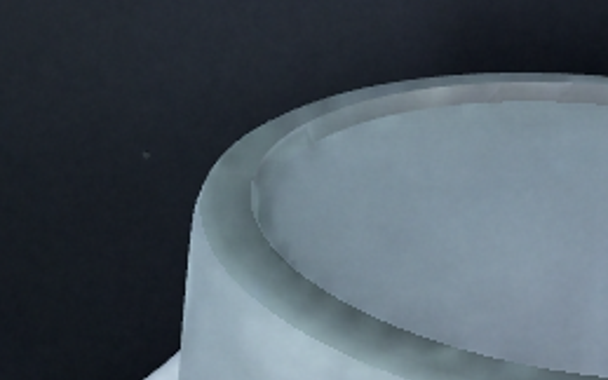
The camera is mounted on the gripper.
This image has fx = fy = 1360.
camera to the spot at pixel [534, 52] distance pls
Close to 0.166m.
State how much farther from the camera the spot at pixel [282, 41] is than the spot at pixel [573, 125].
By about 0.030m.
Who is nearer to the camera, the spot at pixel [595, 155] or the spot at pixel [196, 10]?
Closer: the spot at pixel [595, 155]
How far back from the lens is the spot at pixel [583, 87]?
About 0.149m.
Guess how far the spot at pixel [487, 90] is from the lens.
About 0.149m.
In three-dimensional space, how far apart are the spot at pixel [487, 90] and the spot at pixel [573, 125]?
My estimate is 0.011m.
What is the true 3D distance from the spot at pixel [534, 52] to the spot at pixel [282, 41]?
It's about 0.031m.
